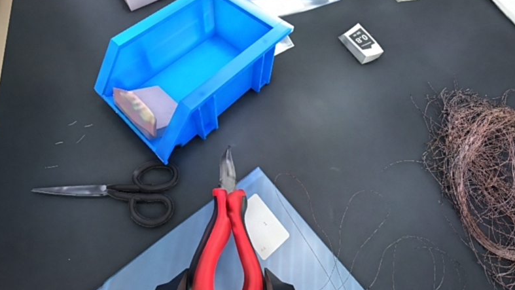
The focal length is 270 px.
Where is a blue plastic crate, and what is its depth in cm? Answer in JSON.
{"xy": [205, 42], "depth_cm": 37.9}
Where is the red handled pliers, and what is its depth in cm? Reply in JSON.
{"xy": [196, 281], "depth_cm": 16.8}
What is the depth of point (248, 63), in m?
0.266
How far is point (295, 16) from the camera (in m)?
0.415
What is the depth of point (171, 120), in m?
0.251
